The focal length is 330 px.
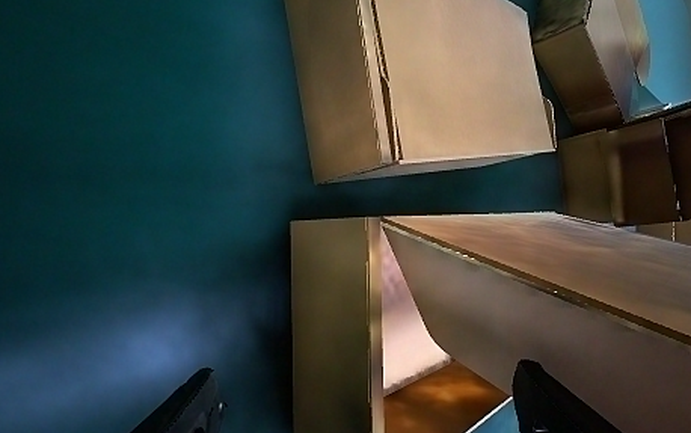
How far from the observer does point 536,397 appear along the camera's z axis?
79 mm

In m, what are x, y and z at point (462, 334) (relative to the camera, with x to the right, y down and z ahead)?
(0.041, 0.042, 0.114)

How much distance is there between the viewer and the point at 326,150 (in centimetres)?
17.5

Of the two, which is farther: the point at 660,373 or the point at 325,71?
the point at 325,71

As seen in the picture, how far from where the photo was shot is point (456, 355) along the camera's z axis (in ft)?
0.402

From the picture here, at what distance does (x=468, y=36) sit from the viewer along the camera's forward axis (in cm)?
19.7

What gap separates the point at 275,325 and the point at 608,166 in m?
0.419

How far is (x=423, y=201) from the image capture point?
0.246 meters

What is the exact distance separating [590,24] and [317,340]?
44.3cm

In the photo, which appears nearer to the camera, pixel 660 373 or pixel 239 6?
pixel 660 373

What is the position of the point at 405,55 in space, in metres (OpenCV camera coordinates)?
(0.029, -0.076, 0.159)

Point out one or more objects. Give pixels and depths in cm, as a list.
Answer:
- brown cardboard box (439, 61): 17.6 cm

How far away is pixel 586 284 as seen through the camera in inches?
3.25

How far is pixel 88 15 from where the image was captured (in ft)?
0.435

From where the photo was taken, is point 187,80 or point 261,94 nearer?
point 187,80

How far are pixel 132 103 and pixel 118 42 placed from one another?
0.024 meters

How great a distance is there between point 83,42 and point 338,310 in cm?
14.1

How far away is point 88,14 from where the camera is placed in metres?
0.133
